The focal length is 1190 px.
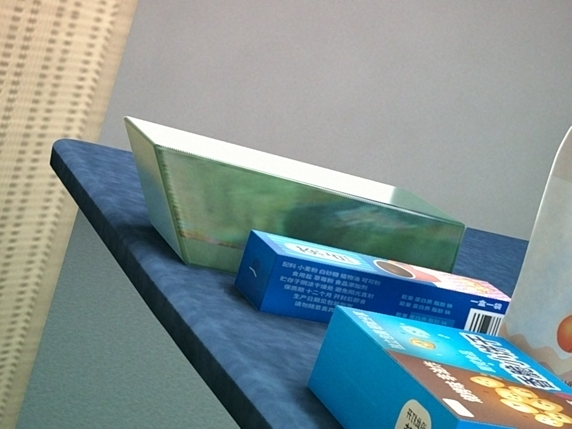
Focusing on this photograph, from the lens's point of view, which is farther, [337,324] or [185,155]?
[185,155]

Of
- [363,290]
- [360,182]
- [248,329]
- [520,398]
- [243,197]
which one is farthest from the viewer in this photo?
[360,182]

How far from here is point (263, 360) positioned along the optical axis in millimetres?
767

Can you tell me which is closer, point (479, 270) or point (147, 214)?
point (147, 214)

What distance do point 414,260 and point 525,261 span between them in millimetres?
228

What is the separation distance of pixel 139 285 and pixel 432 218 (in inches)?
9.90

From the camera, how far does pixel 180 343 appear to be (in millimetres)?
828

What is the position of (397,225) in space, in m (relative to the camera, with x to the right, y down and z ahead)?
(0.093, 0.010, 0.991)

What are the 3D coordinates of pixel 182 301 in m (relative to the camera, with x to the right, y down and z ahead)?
(-0.073, 0.062, 0.846)

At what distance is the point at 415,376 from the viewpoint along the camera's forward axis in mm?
638

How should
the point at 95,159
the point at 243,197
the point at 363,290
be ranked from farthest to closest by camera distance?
the point at 95,159, the point at 243,197, the point at 363,290

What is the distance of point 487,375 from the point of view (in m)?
0.68

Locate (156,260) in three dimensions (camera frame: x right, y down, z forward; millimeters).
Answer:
(-100, 36, 926)

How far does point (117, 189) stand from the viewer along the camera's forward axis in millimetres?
1132

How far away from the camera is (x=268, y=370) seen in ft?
2.47

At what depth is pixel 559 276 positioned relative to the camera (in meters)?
0.75

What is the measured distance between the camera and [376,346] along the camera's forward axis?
2.222 feet

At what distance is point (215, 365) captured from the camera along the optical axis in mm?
766

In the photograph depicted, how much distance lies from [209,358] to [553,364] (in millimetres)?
221

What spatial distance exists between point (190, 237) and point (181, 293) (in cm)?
8.8

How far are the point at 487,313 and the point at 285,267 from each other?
17.7 centimetres

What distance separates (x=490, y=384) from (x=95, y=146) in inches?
29.23
